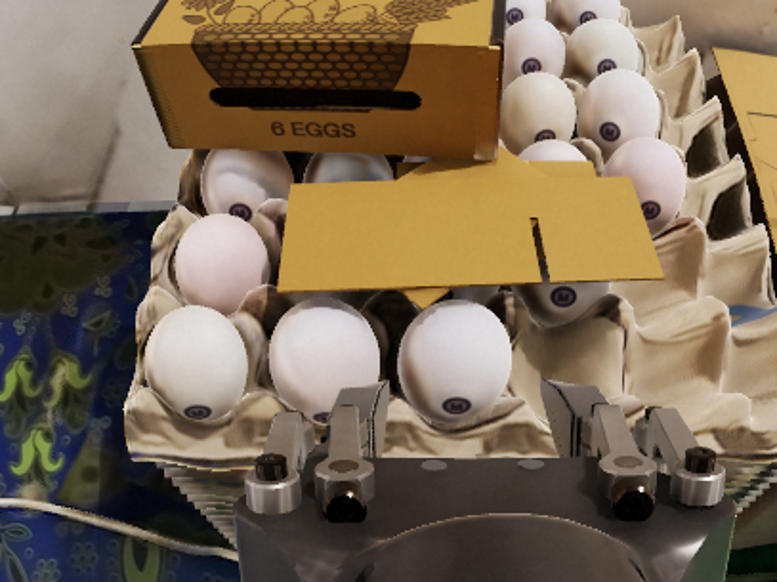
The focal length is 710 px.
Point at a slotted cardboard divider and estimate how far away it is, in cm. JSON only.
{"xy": [497, 220], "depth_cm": 27.6}
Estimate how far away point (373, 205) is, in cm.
27.9
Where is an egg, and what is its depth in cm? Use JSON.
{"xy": [453, 359], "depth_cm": 25.0}
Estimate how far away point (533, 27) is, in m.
0.370
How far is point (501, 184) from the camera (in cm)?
29.0
